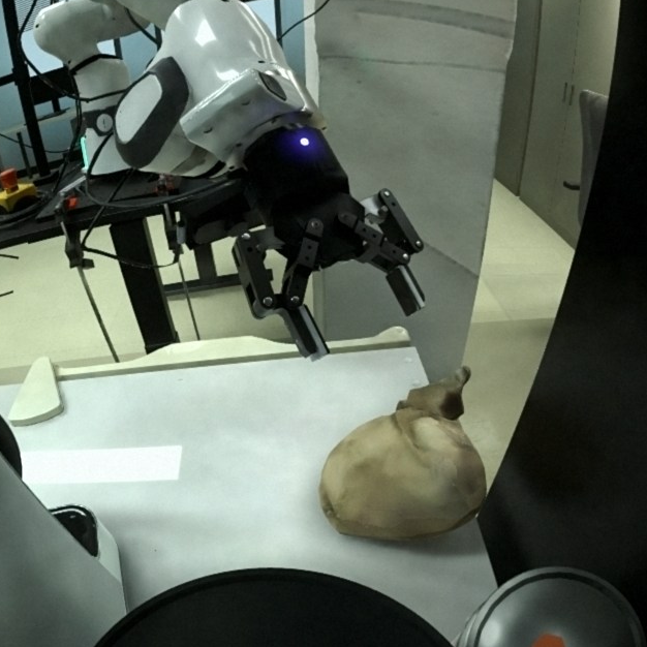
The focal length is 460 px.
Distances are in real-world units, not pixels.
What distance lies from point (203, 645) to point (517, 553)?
0.259m

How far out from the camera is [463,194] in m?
1.184

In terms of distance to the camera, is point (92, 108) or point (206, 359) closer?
point (206, 359)

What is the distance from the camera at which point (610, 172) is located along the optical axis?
18.2 cm

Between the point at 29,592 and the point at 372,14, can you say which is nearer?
the point at 29,592

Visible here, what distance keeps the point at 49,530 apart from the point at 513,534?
32.2 cm

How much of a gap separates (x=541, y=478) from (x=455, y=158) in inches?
40.29

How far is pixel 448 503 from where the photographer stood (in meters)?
0.295

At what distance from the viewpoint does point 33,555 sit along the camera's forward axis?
18.1cm

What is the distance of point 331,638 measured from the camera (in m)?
0.137

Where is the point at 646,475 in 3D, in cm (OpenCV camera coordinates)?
(14.9, 6.6, 16.7)

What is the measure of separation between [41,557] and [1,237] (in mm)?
839

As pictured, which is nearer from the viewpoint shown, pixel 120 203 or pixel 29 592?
pixel 29 592

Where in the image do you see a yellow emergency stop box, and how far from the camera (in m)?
(25, 197), 0.827 m

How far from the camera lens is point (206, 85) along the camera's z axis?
33.1cm

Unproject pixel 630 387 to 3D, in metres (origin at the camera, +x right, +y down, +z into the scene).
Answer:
(0.144, 0.026, 0.181)

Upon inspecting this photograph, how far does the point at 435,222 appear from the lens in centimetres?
123.0

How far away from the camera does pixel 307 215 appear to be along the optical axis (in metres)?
0.335
